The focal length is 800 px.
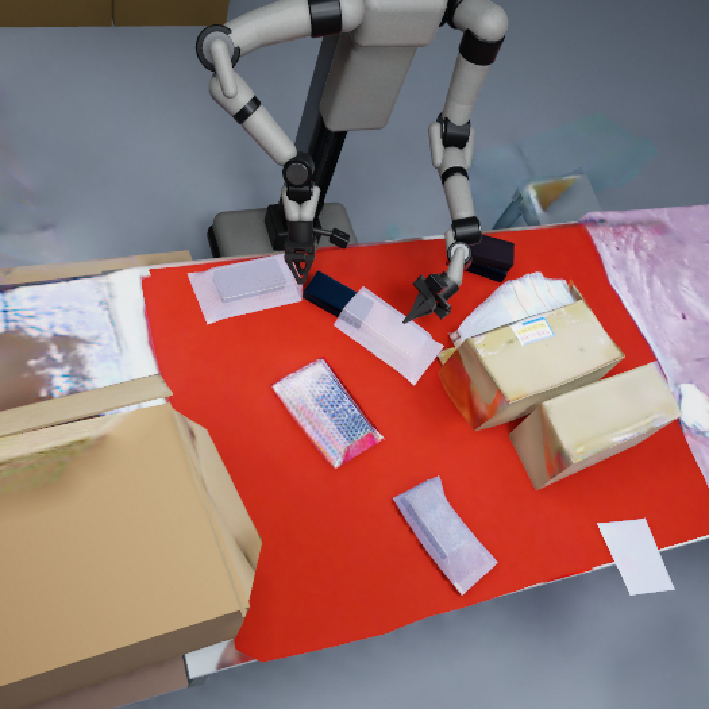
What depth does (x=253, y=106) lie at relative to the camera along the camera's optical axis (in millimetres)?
1660

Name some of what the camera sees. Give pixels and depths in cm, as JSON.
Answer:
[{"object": "brown carton", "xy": [130, 500], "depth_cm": 128.5}, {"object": "bubble wrap bag", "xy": [404, 354], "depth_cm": 184.1}, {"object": "open tan cardboard box", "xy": [571, 359], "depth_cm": 179.2}]

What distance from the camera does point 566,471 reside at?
174.6 cm

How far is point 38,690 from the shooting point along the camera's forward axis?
49.05 inches

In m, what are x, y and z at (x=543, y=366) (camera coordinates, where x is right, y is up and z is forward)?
(0.412, -0.027, 1.763)

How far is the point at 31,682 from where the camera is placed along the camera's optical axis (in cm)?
116.7

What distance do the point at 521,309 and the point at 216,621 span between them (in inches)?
40.46

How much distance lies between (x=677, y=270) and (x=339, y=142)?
1.000 m

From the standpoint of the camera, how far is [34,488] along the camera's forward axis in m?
1.256

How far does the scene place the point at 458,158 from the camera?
194.8 centimetres

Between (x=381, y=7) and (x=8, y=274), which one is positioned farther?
(x=8, y=274)

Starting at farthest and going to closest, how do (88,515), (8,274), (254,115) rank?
1. (8,274)
2. (254,115)
3. (88,515)

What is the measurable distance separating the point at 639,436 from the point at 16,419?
1.288m

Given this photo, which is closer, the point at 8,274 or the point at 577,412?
the point at 577,412

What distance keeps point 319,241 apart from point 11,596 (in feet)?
5.648

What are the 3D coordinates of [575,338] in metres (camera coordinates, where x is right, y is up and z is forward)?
(0.498, 0.035, 1.824)

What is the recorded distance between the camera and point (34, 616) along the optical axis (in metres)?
1.164

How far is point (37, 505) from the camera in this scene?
124.3 centimetres
